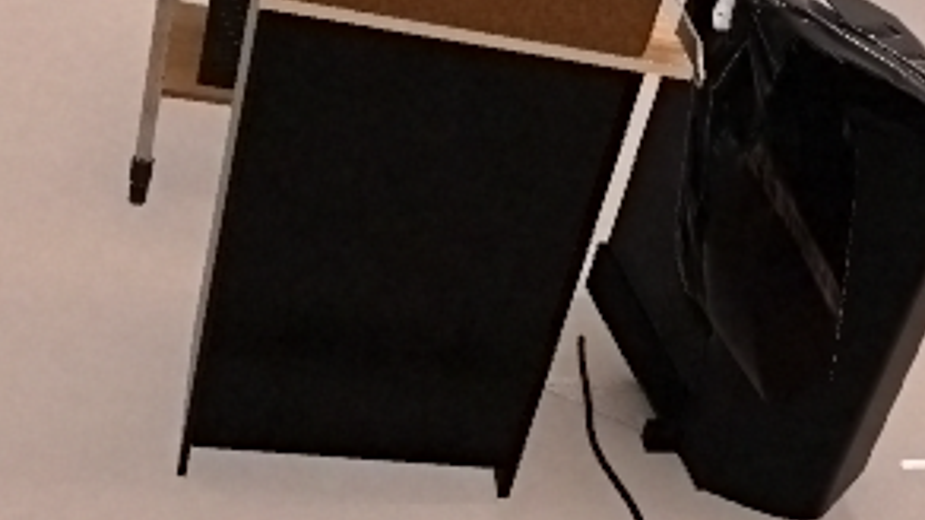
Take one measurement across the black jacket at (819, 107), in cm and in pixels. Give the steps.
True span ≈ 39.6 cm
Edges: (684, 283), (893, 13)
Span in pixels = √((893 - 684)² + (283 - 13)²) = 341 px
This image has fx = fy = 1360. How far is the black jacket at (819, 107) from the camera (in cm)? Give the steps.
Depth = focal length × true span / span in pixels = 1360 × 39.6 / 341 = 157.9 cm
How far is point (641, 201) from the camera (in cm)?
177.7
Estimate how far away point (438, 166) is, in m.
1.259
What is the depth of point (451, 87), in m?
1.222
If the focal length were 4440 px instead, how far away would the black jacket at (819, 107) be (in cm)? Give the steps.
Depth = focal length × true span / span in pixels = 4440 × 39.6 / 341 = 515.6 cm
